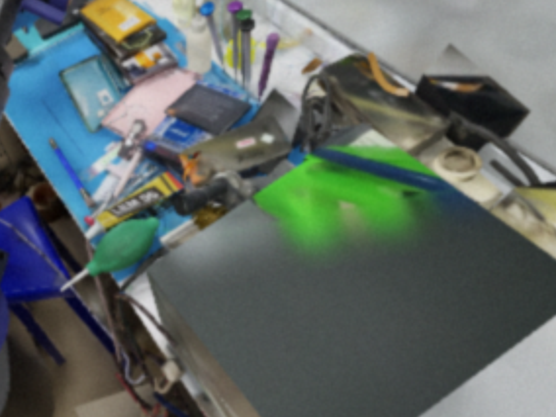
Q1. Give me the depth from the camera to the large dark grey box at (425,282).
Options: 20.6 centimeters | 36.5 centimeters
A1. 36.5 centimeters

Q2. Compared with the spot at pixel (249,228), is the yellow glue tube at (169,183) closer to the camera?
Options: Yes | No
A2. No

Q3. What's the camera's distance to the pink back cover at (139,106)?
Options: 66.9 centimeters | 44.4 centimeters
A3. 66.9 centimeters

